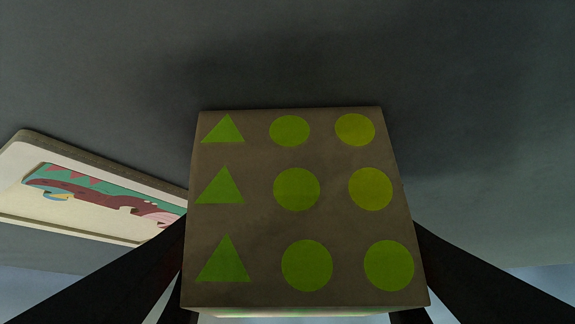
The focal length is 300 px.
<question>Is the cube's width under 100 mm? Return a boolean.</question>
<answer>True</answer>
<question>Let me know the depth of the cube.</question>
<answer>~75 mm</answer>
